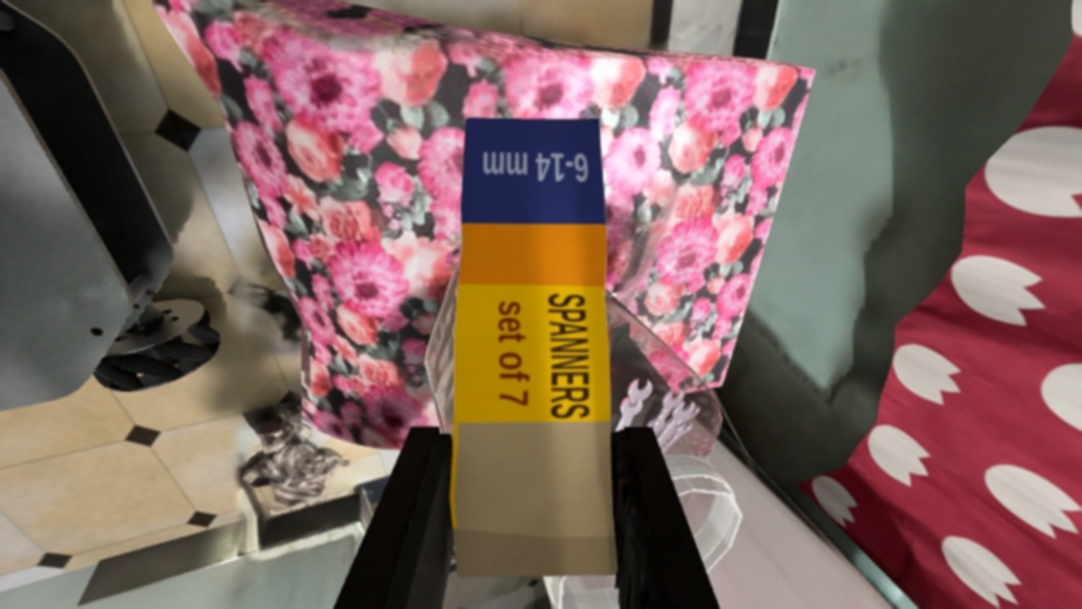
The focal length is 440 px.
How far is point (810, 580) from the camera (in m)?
0.71
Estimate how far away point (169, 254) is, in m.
0.69
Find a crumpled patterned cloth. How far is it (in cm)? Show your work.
Location: (278, 470)
Opposite edges: (242, 483), (309, 434)
Span in pixels = √((309 - 242)² + (483 - 434)²) = 83 px
True span ≈ 20.0 cm
Distance = focal length · true span / span in pixels = 440 · 20.0 / 83 = 106.0 cm
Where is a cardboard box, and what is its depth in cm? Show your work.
Location: (533, 527)
Opposite edges: (523, 118), (534, 576)
Span in pixels = √((534 - 523)² + (576 - 118)²) = 458 px
True span ≈ 10.8 cm
Distance = focal length · true span / span in pixels = 440 · 10.8 / 458 = 10.4 cm
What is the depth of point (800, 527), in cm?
78.1
